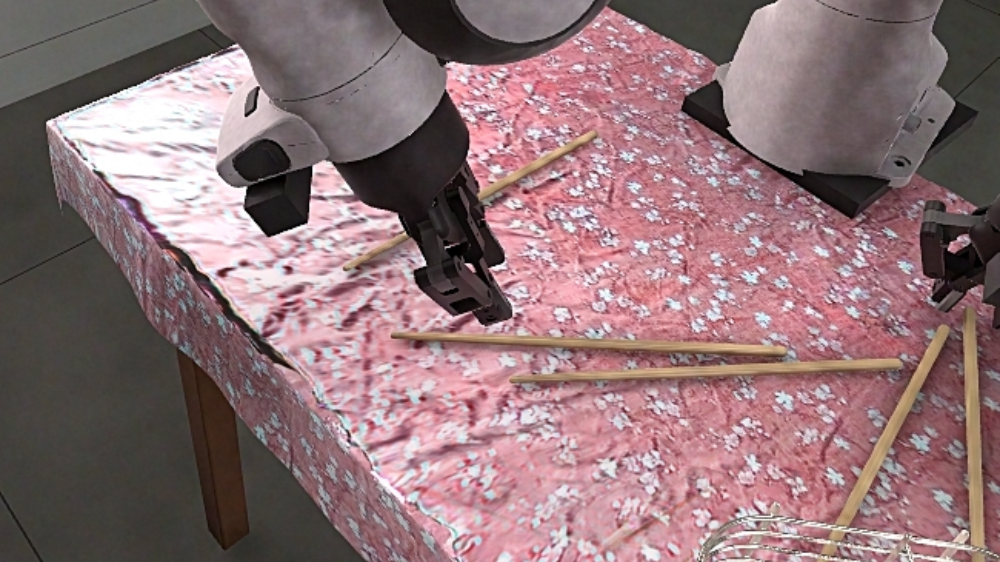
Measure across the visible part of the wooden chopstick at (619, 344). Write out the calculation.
Real size ~ 26.6 cm
Edge pixels: (391, 334), (787, 352)
Apparent size = sqrt((787 - 391)**2 + (352 - 334)**2) = 396 px
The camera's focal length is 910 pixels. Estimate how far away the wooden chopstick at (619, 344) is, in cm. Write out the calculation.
Distance from the camera = focal length * real size / apparent size = 910 * 26.6 / 396 = 61.1 cm
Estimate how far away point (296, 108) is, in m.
0.45
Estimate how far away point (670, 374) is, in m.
0.59
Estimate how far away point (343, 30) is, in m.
0.42
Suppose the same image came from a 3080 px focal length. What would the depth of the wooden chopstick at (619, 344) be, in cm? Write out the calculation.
Distance from the camera = focal length * real size / apparent size = 3080 * 26.6 / 396 = 206.9 cm
